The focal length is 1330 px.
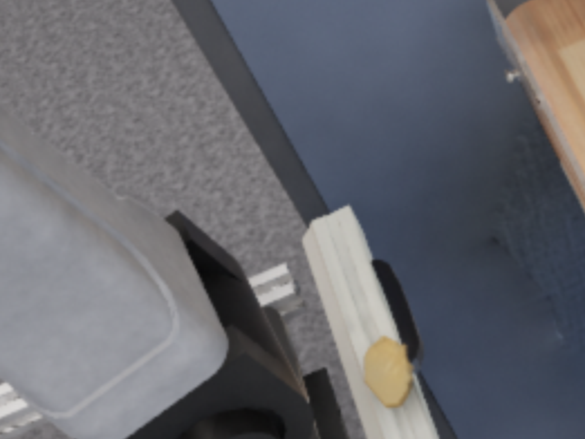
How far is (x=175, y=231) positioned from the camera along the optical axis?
0.438 metres

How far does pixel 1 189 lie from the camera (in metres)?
0.340

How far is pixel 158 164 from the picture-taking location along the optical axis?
1.572 m

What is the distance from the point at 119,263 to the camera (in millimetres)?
375

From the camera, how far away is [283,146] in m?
0.773

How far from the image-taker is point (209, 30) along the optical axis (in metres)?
0.698

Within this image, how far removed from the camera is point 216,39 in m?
0.703

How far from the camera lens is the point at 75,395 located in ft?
1.294

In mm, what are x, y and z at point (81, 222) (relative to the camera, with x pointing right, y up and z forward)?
(-57, -1, 365)

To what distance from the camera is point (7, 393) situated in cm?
68.2
